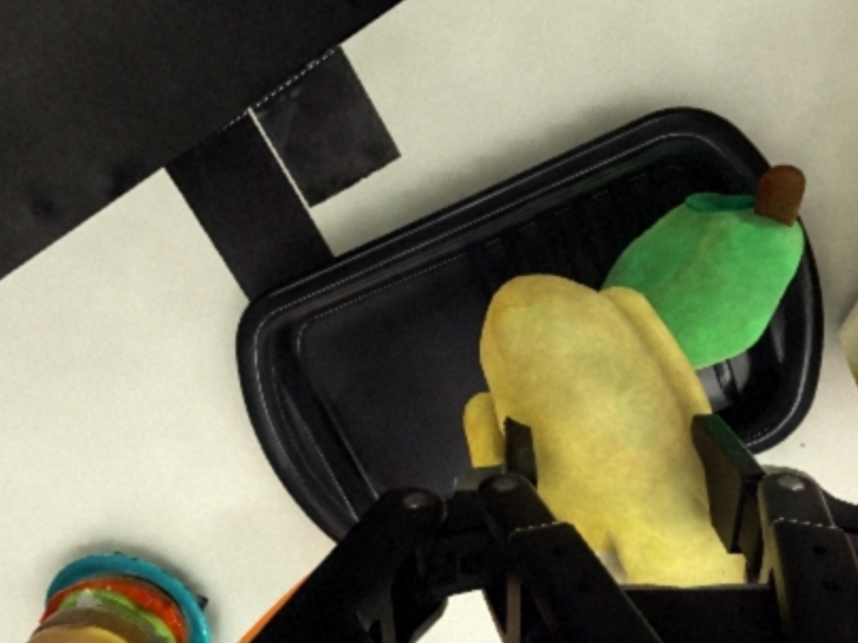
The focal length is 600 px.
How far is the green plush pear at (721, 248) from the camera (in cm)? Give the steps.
Actual span ≈ 4.8 cm
Edges: (673, 209), (781, 297)
Apparent span = √((781 − 673)² + (297 − 209)²) = 139 px
Distance from the camera = focal length × actual span ÷ apparent span = 600 × 4.8 ÷ 139 = 20.7 cm
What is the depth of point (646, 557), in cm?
15.2
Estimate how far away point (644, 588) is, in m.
0.100
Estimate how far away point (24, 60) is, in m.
1.000
